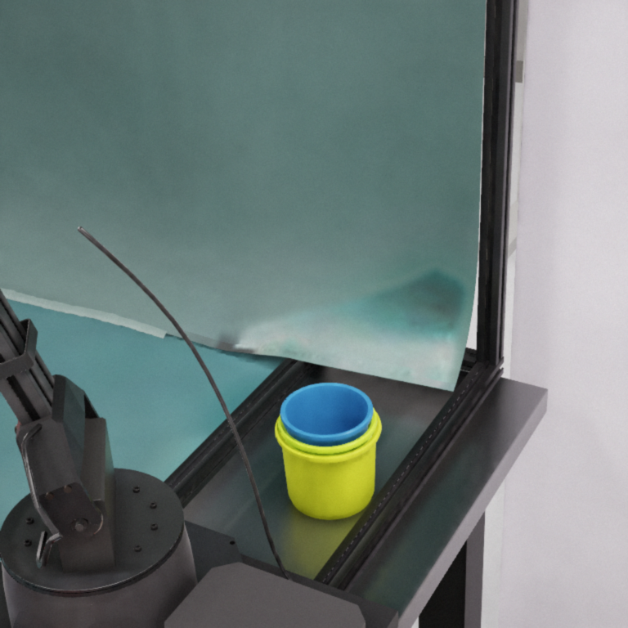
Compared with the blue cup located at (321, 427), is point (37, 197) closer to the camera? Reply YES or NO. Answer: NO.
What is the distance between the camera and the yellow-green cup located at (346, 473), in inches? Number only. Answer: 35.8
What's the depth to point (302, 376), in inches? Number only. Answer: 43.2
Quick one: depth of point (347, 459), in inches? Number only. Answer: 35.3
